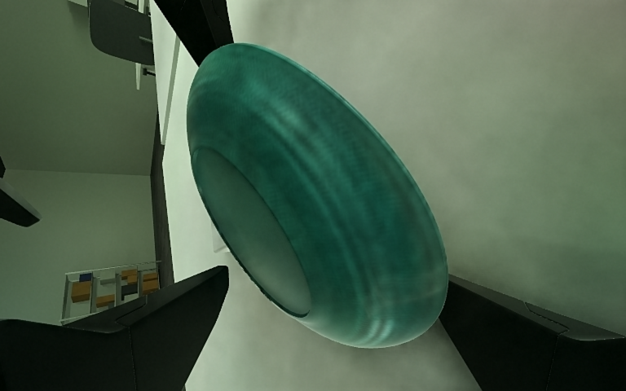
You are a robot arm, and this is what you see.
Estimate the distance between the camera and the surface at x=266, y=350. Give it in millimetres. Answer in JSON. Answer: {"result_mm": 243}
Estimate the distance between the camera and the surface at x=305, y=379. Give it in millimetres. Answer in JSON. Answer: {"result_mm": 193}
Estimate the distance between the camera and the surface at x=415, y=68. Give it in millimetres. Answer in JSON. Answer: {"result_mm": 122}
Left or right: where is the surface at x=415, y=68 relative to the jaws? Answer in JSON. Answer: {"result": "right"}
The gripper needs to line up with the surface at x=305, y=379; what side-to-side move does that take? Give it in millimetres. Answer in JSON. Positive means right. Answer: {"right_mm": -12}
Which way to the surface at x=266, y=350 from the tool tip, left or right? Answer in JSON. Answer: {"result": "left"}
